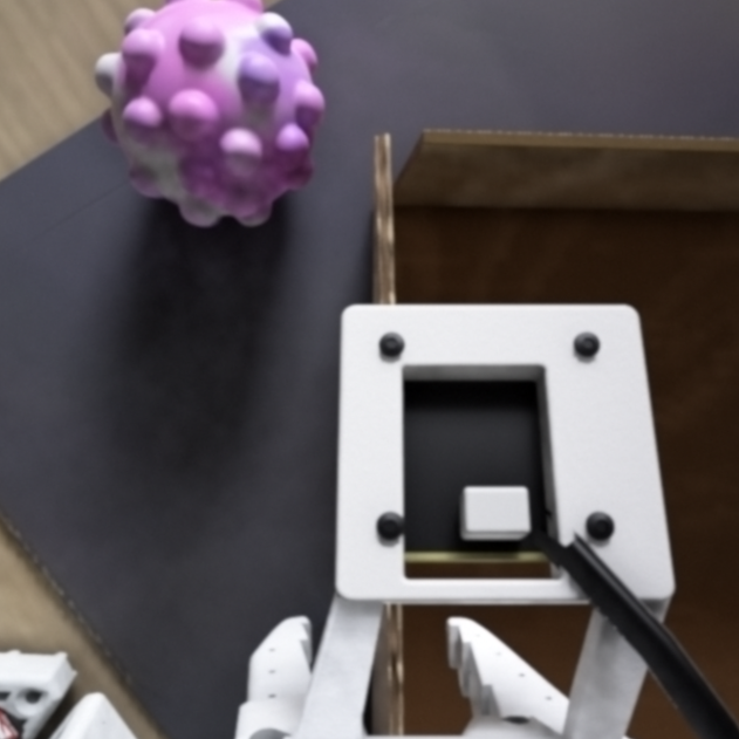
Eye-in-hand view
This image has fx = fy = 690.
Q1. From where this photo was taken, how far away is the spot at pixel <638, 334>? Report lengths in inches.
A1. 4in

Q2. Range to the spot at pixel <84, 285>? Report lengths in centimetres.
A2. 24cm

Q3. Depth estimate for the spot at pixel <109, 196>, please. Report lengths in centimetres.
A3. 23cm

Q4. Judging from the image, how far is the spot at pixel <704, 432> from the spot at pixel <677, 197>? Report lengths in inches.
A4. 3in

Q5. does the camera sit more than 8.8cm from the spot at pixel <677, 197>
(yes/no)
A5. yes

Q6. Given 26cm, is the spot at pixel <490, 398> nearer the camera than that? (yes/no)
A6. yes

